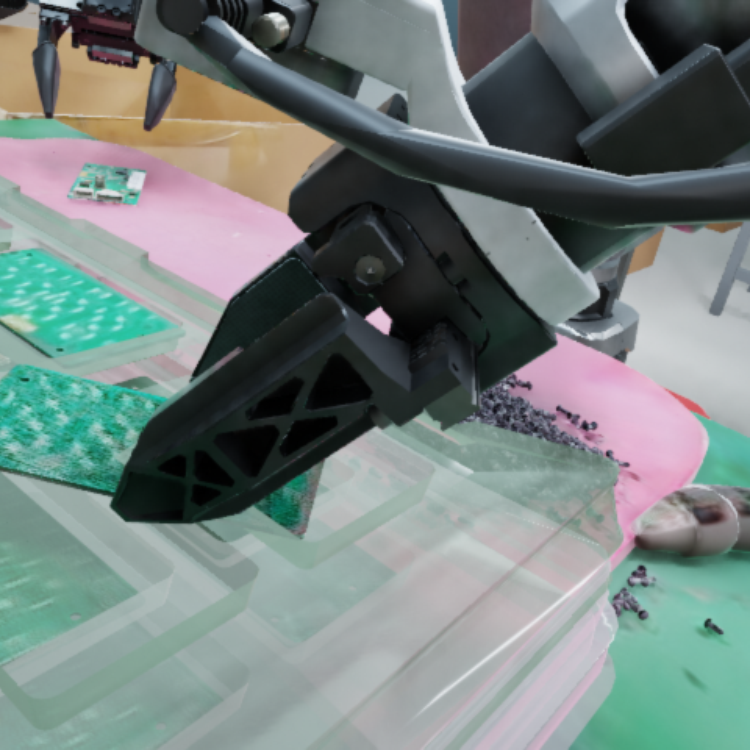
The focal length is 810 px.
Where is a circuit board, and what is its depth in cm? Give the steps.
Position in the image: (111, 178)
Edge pixels: (75, 180), (141, 188)
Size in the image = sqrt((141 - 75)^2 + (188 - 180)^2) = 66 px
True size: about 4.8 cm
Distance from the camera = focal length * true size / size in the image = 810 * 4.8 / 66 = 58.9 cm
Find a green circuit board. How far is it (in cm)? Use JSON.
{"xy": [61, 319], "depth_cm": 27.9}
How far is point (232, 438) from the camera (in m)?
0.166
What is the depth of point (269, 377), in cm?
15.7
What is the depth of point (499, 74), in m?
0.161
